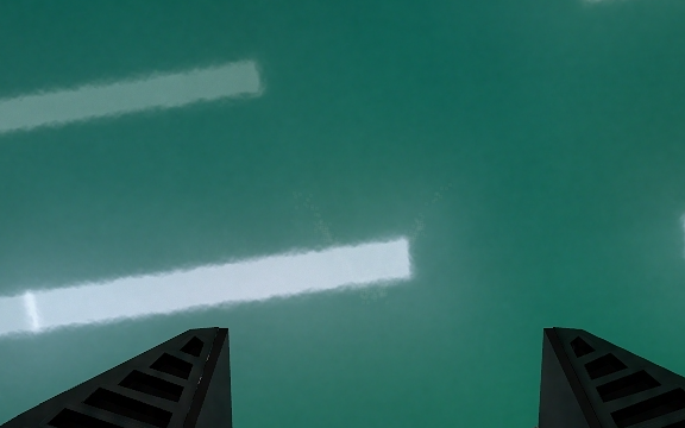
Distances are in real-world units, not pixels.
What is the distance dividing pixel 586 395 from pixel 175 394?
0.041 meters

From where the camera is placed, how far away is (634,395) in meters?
0.097

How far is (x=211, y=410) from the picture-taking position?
0.101 meters

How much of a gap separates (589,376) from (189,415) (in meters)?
0.041

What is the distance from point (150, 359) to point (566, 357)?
0.045 m

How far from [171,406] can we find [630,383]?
47mm

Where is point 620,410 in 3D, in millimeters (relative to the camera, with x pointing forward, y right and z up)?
(95, 27, -19)

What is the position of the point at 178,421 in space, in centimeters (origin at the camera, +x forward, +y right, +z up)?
(9.3, -1.5, -2.0)

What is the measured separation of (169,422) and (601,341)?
48mm

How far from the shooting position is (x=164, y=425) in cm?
9.5

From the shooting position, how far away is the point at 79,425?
0.095 meters

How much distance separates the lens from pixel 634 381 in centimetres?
10.2

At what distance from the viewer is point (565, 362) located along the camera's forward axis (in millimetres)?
104

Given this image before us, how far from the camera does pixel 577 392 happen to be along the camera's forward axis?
0.321 ft

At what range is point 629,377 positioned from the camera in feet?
0.333

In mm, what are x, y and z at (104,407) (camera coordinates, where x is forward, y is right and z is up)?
(98, -24, -19)

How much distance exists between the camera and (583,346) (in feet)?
0.359
